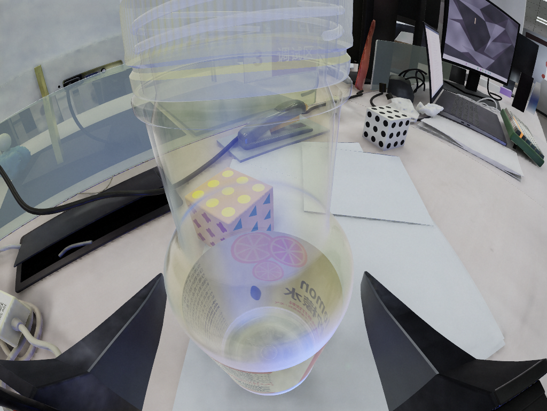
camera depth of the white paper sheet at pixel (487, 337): 15 cm
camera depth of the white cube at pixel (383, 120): 36 cm
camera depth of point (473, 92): 84 cm
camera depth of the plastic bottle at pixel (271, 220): 4 cm
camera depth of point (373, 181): 32 cm
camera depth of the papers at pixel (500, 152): 41 cm
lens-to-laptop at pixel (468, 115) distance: 54 cm
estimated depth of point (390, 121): 35 cm
